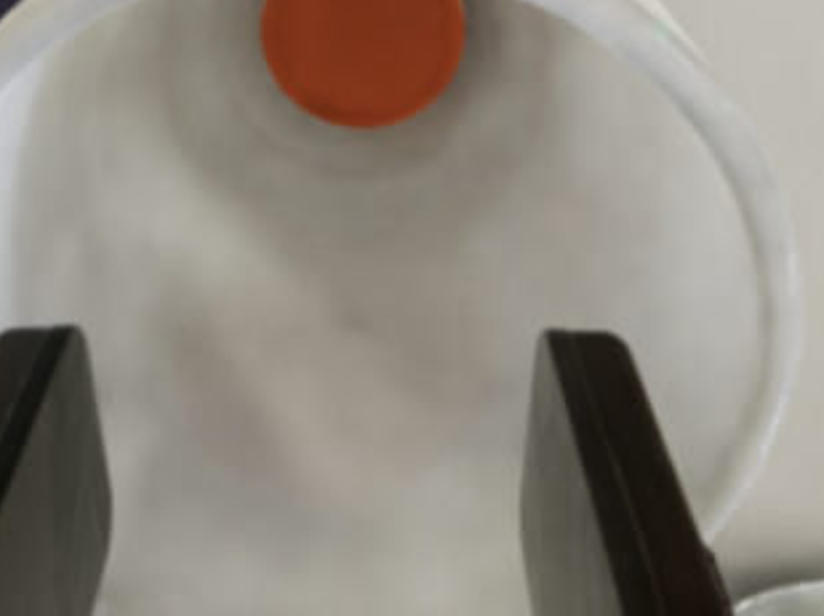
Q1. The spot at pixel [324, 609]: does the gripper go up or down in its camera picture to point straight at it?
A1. down

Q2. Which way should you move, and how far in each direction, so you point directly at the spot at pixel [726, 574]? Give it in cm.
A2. right by 8.8, down by 13.3

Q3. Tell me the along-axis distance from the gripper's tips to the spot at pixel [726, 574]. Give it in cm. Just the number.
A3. 10.7

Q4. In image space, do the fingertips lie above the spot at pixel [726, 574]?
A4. yes

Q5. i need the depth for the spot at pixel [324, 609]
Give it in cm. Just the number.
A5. 12.2

